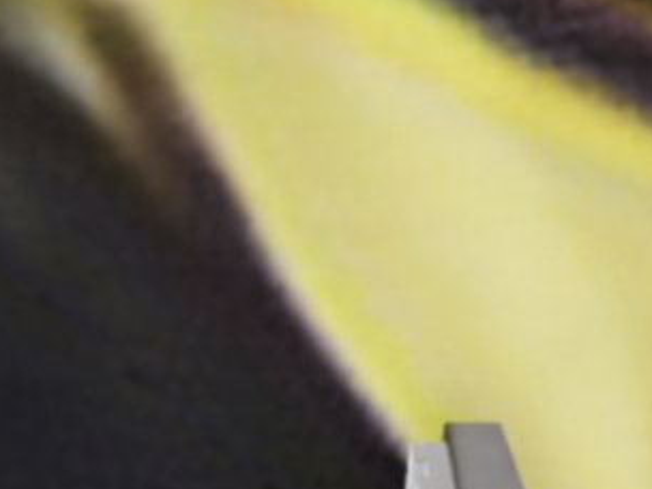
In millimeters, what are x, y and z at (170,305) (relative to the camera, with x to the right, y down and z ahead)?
(-15, 6, 150)

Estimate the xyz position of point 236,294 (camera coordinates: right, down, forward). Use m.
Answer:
(-0.008, 0.005, 0.151)

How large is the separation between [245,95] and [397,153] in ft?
0.05

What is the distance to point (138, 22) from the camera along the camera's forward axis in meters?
0.15

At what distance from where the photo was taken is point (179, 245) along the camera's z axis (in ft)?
0.49

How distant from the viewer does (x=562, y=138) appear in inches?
6.24

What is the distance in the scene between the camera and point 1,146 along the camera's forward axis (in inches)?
5.75

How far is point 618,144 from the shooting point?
0.524ft

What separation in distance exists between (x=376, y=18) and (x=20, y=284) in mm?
42

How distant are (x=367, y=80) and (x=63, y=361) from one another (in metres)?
0.04

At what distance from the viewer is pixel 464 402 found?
157mm

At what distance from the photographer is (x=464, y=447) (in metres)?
0.13

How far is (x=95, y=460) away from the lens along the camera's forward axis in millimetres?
152

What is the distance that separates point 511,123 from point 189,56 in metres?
0.03

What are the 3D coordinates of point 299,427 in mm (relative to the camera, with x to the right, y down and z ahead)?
(-3, 18, 154)

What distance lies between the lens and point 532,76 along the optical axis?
0.16 m

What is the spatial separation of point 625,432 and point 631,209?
2.2 cm

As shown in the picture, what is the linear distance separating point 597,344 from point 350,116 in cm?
3.3
